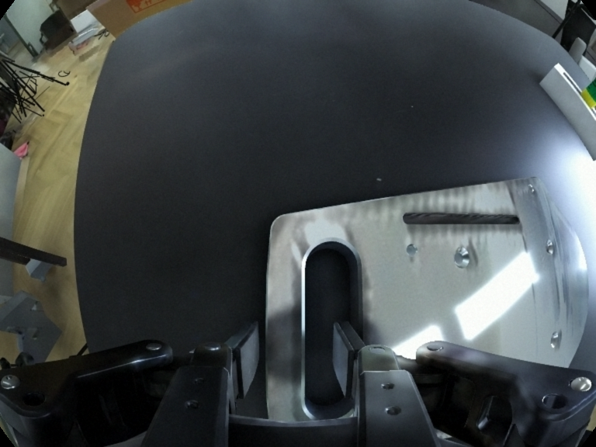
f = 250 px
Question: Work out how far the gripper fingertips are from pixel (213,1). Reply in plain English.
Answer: It's 404 mm.

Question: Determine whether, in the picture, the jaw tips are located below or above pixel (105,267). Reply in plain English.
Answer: In the picture, the jaw tips are below pixel (105,267).

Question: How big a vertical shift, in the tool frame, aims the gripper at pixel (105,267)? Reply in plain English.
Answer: It's 30 mm up.

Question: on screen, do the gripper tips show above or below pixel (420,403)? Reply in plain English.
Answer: The gripper tips appear above pixel (420,403) in the shot.

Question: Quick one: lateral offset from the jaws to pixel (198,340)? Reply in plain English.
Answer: It comes to 55 mm left.

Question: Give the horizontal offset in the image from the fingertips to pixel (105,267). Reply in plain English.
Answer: About 128 mm left.

